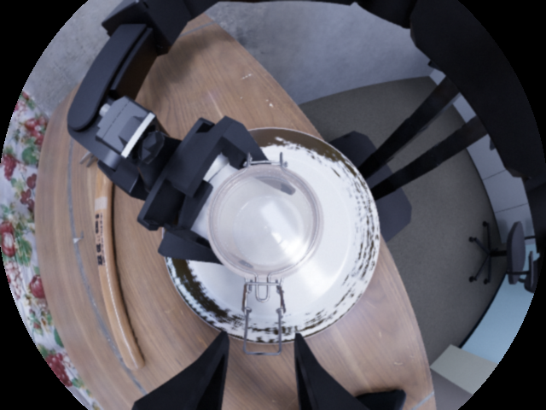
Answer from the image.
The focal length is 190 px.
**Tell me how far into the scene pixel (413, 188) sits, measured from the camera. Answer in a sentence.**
The distance from the camera to pixel (413, 188) is 113.8 centimeters.

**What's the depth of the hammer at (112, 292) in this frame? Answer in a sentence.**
The z-distance from the camera to the hammer at (112, 292) is 17.9 centimeters.

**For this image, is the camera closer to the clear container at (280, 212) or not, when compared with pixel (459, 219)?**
yep

